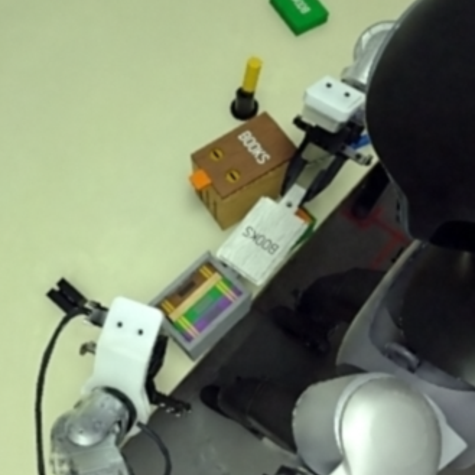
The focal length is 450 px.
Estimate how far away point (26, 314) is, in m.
0.633
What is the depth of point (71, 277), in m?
0.643
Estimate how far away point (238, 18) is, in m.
0.758
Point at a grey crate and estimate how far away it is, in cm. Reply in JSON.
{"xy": [233, 312], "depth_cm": 53.1}
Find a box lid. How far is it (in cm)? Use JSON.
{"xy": [314, 15], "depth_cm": 72.1}
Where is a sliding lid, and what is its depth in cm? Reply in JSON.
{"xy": [247, 243], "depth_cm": 54.4}
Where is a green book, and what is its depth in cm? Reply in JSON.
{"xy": [184, 324], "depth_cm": 53.5}
